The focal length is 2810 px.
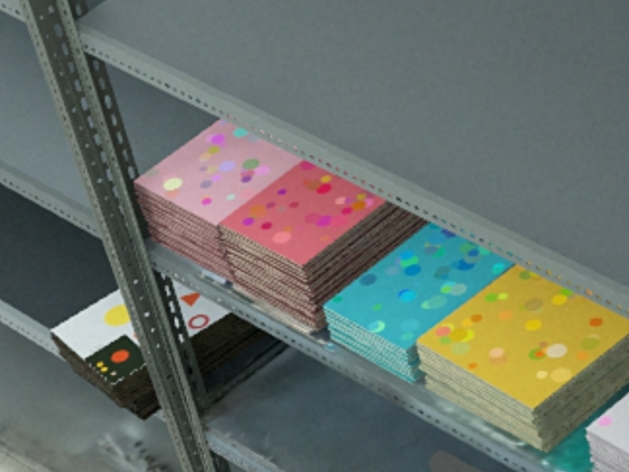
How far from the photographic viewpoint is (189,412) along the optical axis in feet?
16.856

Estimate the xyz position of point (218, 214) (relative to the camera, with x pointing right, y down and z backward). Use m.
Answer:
(-0.161, -0.036, -4.711)

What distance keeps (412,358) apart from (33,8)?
0.849 metres

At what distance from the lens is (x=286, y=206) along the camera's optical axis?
15.318 ft

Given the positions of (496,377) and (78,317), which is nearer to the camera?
(496,377)

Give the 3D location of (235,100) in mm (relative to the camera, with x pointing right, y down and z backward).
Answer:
(-122, -210, -4359)

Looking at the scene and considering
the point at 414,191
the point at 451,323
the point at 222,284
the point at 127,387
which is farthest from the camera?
the point at 127,387

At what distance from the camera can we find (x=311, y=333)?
4.623 meters

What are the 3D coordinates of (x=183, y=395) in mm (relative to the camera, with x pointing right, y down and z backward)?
(-238, 289, -5110)

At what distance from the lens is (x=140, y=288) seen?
4986mm

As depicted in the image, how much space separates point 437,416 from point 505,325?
0.181 metres

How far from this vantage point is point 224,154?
4840mm

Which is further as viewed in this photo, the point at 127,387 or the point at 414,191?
the point at 127,387

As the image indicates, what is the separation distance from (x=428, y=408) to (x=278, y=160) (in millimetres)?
590

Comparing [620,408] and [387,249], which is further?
[387,249]

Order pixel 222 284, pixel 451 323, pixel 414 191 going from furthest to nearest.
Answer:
pixel 222 284 > pixel 451 323 > pixel 414 191

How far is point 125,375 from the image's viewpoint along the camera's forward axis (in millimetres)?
5108

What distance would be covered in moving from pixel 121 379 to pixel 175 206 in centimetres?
47.7

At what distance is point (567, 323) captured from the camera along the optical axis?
14.334 ft

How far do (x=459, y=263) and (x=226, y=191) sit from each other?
441 mm

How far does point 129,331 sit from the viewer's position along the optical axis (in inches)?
205.02

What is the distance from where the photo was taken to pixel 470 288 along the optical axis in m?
4.521

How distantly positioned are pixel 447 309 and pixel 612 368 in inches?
12.05
